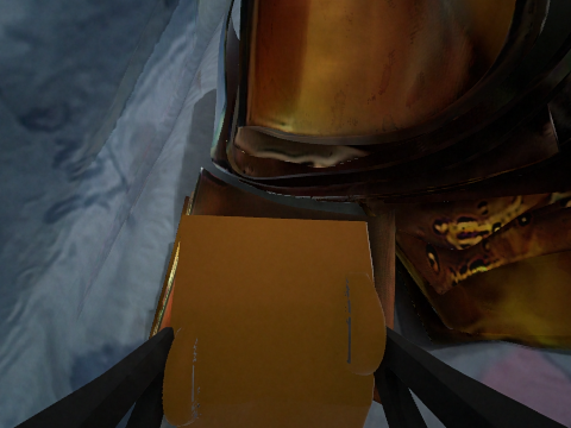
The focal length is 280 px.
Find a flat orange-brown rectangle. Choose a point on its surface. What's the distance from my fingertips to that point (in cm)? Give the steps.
Where the fingertips would meet: at (270, 338), depth ~ 10.6 cm
Flat orange-brown rectangle: at (278, 319), depth ~ 10.6 cm
Ahead = object depth - fingertip depth = 10.6 - 10.6 = 0.0 cm
Right of the fingertips ~ 0.3 cm
Down from the fingertips ~ -0.7 cm
Distance = sqrt(ahead**2 + right**2 + down**2) = sqrt(0.0**2 + 0.3**2 + (-0.7)**2) = 0.8 cm
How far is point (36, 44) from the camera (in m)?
0.157
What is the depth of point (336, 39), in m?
0.145
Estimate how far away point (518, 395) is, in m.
0.188
